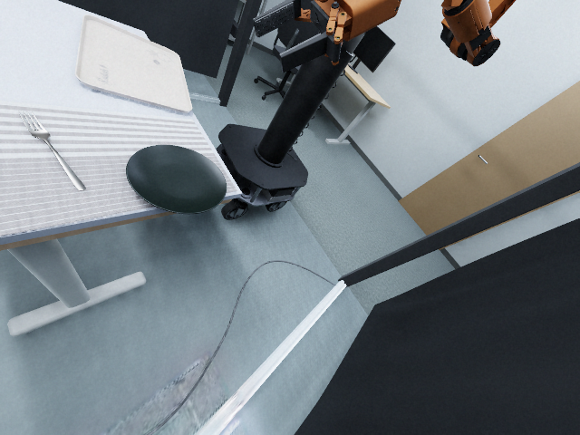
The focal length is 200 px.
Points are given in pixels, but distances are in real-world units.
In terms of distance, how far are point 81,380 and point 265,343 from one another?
64.8 cm

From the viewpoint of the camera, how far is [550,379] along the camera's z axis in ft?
1.253

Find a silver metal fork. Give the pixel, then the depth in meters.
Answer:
[82,188], 0.367 meters

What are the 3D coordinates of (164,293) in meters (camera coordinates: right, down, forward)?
(-0.545, 0.329, 0.860)

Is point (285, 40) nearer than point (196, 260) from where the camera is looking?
No

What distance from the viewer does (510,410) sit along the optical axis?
15.46 inches

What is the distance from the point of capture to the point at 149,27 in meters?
1.362

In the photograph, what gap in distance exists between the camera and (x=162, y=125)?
21.81 inches

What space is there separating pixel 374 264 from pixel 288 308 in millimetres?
588

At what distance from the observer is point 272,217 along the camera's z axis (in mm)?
1440

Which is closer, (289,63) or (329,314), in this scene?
(289,63)

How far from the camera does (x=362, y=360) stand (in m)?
0.882

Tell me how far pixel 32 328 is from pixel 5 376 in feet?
0.392

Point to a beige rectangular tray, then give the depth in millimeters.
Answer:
[138, 66], 630 millimeters

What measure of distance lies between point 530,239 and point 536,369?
61.9 centimetres

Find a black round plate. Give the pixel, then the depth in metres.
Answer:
(179, 180), 0.477 metres

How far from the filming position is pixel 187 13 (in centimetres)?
137.3

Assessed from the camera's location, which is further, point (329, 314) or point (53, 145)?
point (329, 314)

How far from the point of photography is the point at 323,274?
4.626 ft

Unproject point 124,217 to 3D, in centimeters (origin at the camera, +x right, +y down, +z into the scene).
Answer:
(-32.6, -0.1, 39.0)
